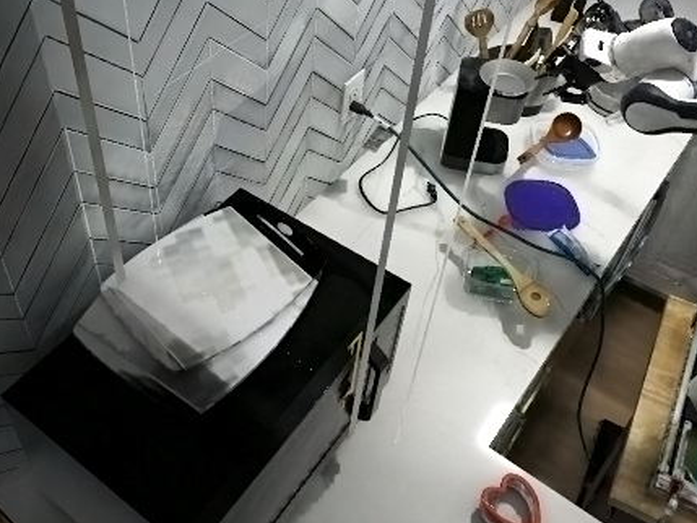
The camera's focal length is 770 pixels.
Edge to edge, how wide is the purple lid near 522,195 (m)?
0.18

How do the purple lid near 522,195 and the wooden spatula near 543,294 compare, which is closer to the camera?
wooden spatula

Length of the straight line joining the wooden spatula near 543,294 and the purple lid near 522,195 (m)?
0.37

